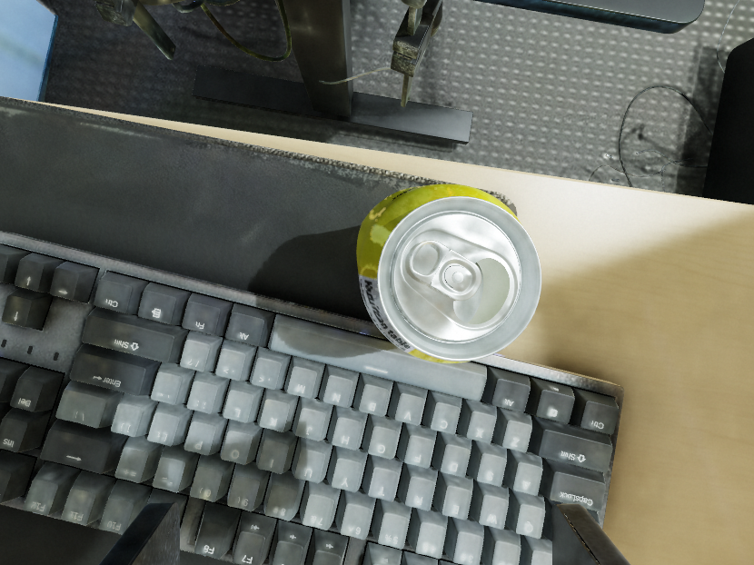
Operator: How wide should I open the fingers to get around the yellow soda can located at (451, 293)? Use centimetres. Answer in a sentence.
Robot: To grasp the yellow soda can located at (451, 293), the gripper must open about 6 centimetres.
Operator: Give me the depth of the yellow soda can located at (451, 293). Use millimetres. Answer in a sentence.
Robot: From the viewpoint of this photo, the yellow soda can located at (451, 293) is 150 millimetres away.
